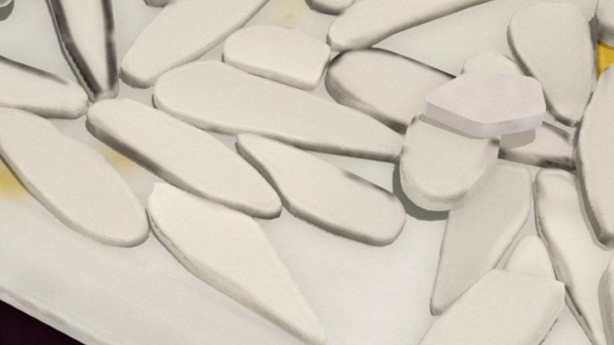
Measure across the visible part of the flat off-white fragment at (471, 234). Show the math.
Actual size: about 1.2 cm
Edge pixels: (447, 218), (502, 256)
Size in the image = sqrt((502 - 447)^2 + (256 - 218)^2) = 67 px
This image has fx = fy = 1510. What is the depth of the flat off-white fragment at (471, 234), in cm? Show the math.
Depth = focal length * actual size / size in the image = 1510 * 1.2 / 67 = 27.0 cm
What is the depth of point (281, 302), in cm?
25.8
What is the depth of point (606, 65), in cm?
28.3
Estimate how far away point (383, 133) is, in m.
0.278
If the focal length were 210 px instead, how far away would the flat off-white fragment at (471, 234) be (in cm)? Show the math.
Depth = focal length * actual size / size in the image = 210 * 1.2 / 67 = 3.8 cm
